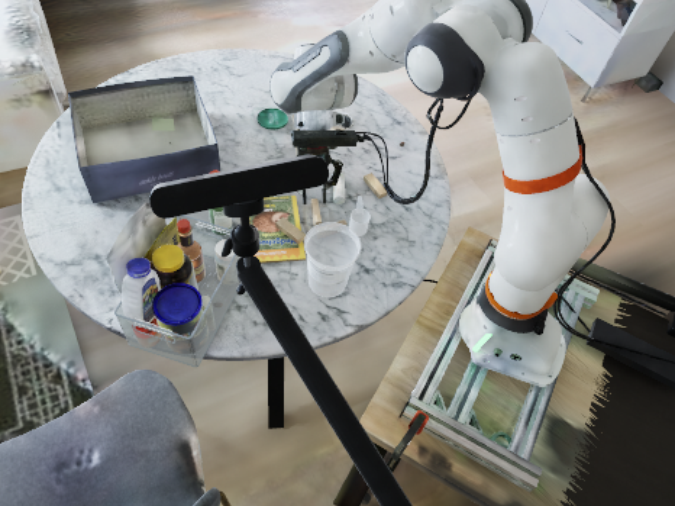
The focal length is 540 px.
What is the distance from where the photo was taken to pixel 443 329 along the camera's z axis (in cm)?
119.2

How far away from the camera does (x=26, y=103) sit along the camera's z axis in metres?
1.94

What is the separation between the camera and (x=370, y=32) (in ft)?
2.87

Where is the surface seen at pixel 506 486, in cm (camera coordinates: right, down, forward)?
(31.4, 43.3, 100.4)

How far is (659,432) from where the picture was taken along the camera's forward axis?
108.8 centimetres

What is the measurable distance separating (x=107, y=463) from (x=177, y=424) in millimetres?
166

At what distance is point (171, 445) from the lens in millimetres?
1253

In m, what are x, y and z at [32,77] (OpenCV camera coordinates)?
(-1.034, -0.595, 1.862)

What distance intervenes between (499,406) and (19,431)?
1423 millimetres

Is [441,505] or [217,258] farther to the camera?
[441,505]

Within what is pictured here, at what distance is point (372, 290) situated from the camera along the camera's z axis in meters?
1.20

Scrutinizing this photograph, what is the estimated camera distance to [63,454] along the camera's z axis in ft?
4.04

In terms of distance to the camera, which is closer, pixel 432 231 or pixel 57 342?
pixel 432 231

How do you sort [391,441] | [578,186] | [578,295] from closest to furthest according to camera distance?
[578,186], [391,441], [578,295]

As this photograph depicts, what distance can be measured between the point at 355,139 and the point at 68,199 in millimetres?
680

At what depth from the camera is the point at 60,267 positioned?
116.1cm

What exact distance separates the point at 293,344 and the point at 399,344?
142.8 centimetres
